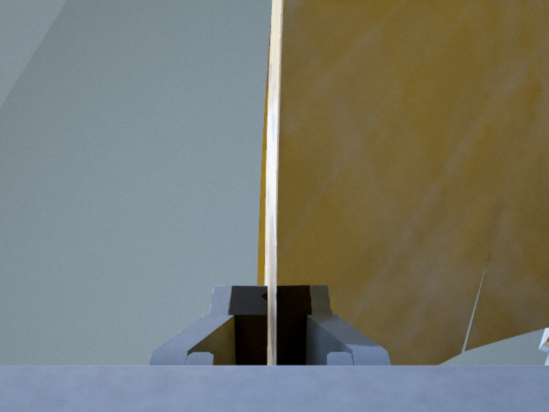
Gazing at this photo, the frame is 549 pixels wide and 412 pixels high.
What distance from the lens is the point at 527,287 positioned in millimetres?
517

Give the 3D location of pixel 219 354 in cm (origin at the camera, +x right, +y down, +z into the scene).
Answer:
(-1.3, 3.6, 16.1)

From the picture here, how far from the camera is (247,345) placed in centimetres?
16.8

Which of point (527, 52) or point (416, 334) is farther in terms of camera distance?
point (416, 334)

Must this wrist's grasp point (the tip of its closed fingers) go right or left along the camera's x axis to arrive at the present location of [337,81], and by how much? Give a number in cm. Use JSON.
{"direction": "right", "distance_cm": 3.2}

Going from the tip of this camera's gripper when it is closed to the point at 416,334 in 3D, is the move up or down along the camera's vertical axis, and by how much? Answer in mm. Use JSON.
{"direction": "down", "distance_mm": 62}

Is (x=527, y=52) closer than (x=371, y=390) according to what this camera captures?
No

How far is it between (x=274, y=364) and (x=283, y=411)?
0.160 feet

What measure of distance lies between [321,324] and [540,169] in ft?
1.151

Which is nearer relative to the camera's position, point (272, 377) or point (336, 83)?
point (272, 377)

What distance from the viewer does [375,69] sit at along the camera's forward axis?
1.114ft

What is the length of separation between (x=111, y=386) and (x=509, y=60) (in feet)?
1.109

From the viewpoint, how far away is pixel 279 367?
0.131m

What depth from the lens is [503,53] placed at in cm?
38.6

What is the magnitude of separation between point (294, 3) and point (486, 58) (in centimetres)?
14.0

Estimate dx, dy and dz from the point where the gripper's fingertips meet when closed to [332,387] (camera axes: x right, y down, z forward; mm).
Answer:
(12, 7, -61)

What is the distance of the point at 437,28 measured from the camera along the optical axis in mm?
349

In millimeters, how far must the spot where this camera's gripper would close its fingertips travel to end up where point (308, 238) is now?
178

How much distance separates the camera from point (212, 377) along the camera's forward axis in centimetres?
12.7

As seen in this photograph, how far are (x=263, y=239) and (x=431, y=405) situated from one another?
0.739 feet

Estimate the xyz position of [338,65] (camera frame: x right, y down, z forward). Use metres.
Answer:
(0.031, -0.069, 0.326)

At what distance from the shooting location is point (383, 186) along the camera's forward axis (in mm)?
382

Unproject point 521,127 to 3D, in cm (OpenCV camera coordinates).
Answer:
(16.0, -5.1, 43.0)

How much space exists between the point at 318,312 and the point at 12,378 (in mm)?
72

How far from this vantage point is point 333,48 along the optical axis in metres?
0.319

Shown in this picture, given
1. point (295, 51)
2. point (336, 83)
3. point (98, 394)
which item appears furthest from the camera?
point (336, 83)

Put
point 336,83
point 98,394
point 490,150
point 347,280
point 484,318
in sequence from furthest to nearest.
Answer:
point 484,318
point 490,150
point 347,280
point 336,83
point 98,394
